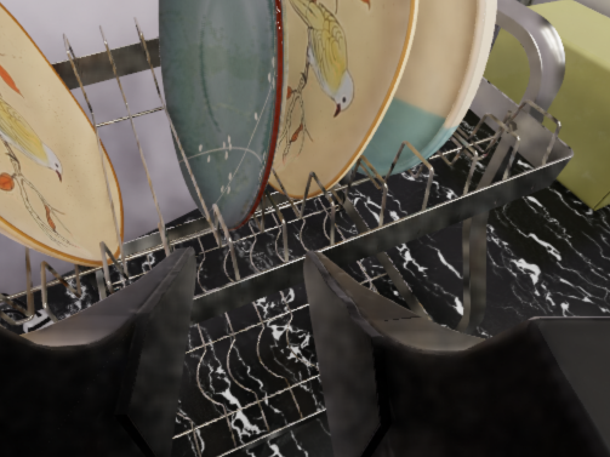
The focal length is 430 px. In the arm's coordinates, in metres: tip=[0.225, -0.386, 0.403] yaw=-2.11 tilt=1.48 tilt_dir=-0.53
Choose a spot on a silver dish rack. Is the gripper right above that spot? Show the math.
Silver dish rack: at (530, 141)
Going straight down, the gripper lands at: (271, 447)
Gap right in the picture ≈ 0.189 m
Gap up in the picture ≈ 0.132 m
Picture right, in the arm's axes = (cos(yaw), sin(yaw)) = (cos(-2.11), sin(-2.11)) = (-0.513, -0.858)
Picture up, in the arm's axes = (-sin(yaw), cos(yaw)) = (0.858, -0.513)
Move = gap right * picture right + gap up * picture up = 0.189 * (-0.513, -0.858) + 0.132 * (0.858, -0.513) = (0.016, -0.230) m
New position = tip + move = (0.225, -0.386) + (0.016, -0.230) = (0.241, -0.616) m
Length of the move = sqrt(0.016^2 + (-0.230)^2) = 0.231 m
Lined up (within 0.02 m)? 0.231 >= 0.02, so no
